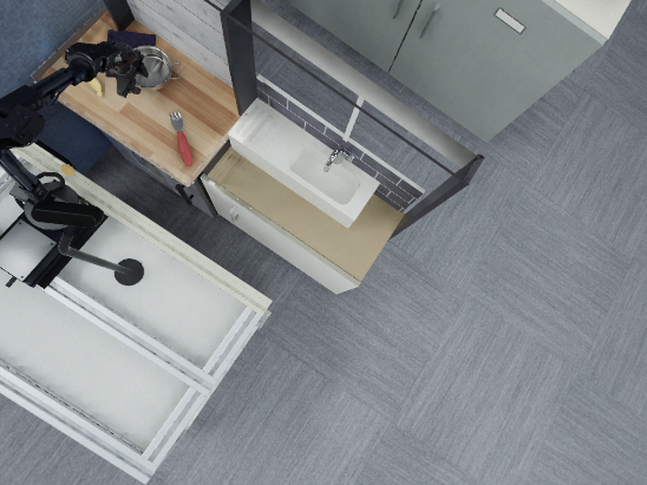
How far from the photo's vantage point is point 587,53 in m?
1.143

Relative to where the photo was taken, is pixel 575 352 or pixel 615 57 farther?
pixel 615 57

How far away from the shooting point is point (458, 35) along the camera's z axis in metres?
1.370

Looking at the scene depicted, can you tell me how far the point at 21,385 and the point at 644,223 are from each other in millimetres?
2044

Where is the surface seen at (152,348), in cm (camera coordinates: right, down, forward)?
(-35.7, 22.3, 108.8)

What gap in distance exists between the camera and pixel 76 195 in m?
1.023

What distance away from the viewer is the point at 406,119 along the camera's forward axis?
82.6 centimetres

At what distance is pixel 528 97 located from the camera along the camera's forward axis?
55.44 inches

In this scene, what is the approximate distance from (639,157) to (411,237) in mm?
1034

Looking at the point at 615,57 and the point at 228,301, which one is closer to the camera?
the point at 228,301

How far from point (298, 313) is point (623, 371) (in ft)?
3.963

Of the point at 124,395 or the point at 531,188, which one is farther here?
the point at 531,188

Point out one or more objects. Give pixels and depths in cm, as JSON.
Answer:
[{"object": "cupboard door", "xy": [288, 251], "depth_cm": 142.1}]

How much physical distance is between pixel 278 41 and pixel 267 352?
1.100 meters

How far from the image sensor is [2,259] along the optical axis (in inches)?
40.10

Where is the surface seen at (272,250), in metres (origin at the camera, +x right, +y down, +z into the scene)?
(-0.167, 0.026, 1.664)

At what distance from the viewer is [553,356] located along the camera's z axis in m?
1.699

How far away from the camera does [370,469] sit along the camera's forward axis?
62.44 inches
